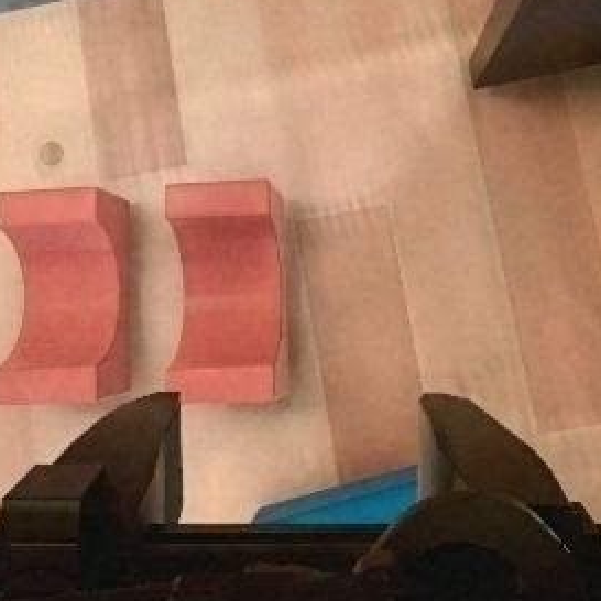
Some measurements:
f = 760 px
1. Gripper aimed at the red arch block at 238,298, within 40 millimeters? Yes or no?
yes
2. Say whether the red block at 91,326 is less than 70 millimeters from the pincer tips. Yes or no?
no
3. For alignment with pixel 111,249, how should the TCP move sideways and vertically in the tool frame? In millimeters, please.
left 59 millimeters; up 31 millimeters
4. If I want the fingers aimed exactly at pixel 208,31, how do I shift them without going forward? In millimeters, please.
left 34 millimeters; up 99 millimeters
5. How much distance separates the camera from the red arch block at 238,298? In millimeters, please.
around 223 millimeters
6. gripper pushed 40 millimeters where it points... still short of pixel 111,249? Yes or no?
yes
7. how far do the fingers have to go forward to get to pixel 208,31
In millimeters, please.
around 103 millimeters
